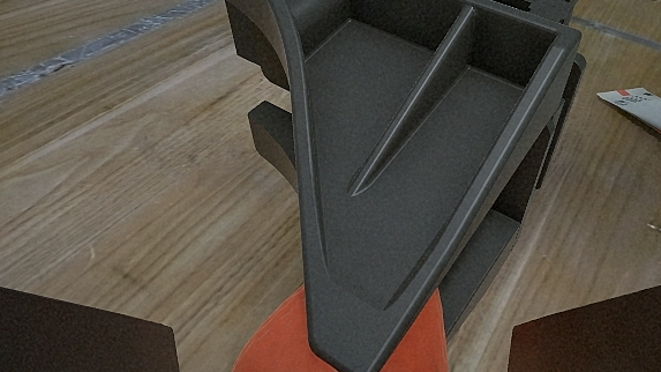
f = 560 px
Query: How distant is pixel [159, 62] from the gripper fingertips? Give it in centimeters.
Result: Approx. 39.3 centimeters.
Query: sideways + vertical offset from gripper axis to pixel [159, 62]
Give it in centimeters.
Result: Left by 15.5 centimeters / down by 2.0 centimeters.
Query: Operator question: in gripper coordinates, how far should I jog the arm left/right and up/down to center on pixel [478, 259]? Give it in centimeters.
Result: Right by 3.6 centimeters / down by 1.4 centimeters.
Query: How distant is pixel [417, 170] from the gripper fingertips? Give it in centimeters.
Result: Approx. 3.8 centimeters.
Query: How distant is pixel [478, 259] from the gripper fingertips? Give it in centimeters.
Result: Approx. 6.6 centimeters.
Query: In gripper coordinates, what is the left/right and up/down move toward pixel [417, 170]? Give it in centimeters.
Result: Right by 1.5 centimeters / up by 2.5 centimeters.
